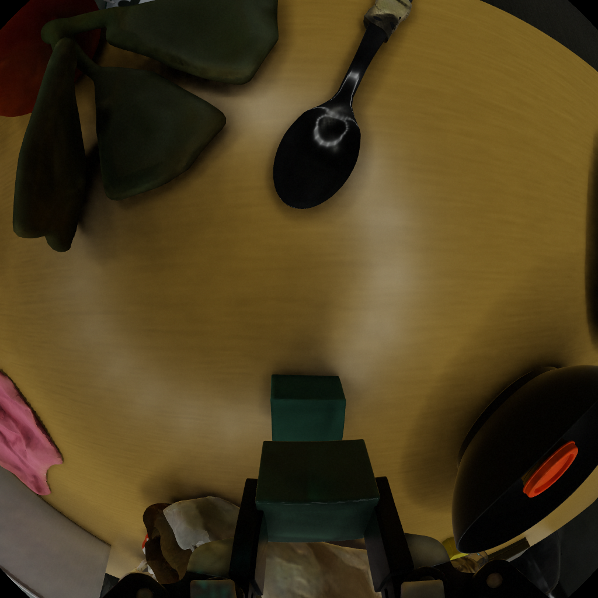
TCP to the black spoon along tool axis (centimeters): 5.9
TCP to the red toy plant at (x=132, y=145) along tool axis (centimeters): 4.4
the red toy plant left/right of gripper: left
end effector lateral offset to the black spoon (centimeters): right by 0.9
